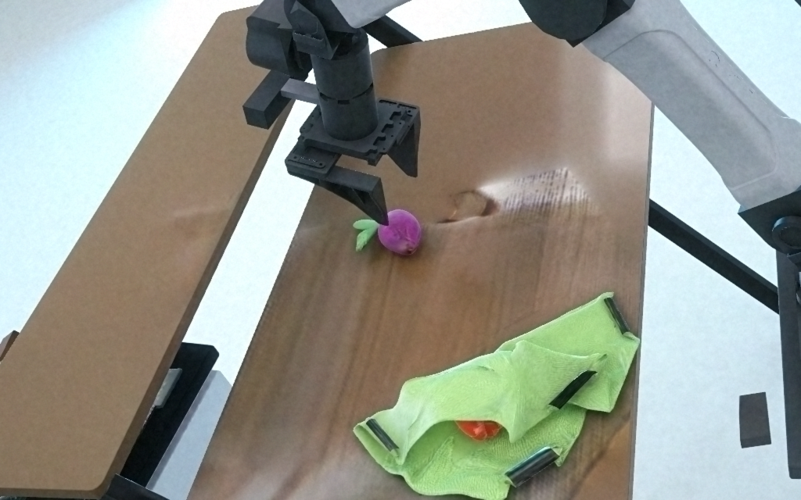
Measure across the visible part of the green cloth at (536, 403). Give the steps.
Real size ≈ 24.8 cm
Endpoints: (386, 470), (631, 361)
Size in the image = √((631 - 386)² + (470 - 361)²) = 268 px
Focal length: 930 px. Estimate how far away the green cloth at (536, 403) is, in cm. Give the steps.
Distance = focal length × real size / size in the image = 930 × 24.8 / 268 = 86.1 cm
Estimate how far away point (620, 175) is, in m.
1.040
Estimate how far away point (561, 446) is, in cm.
80.9
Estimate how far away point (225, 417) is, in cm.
99.1
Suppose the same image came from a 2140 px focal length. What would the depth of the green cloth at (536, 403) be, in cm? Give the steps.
Distance = focal length × real size / size in the image = 2140 × 24.8 / 268 = 198.0 cm
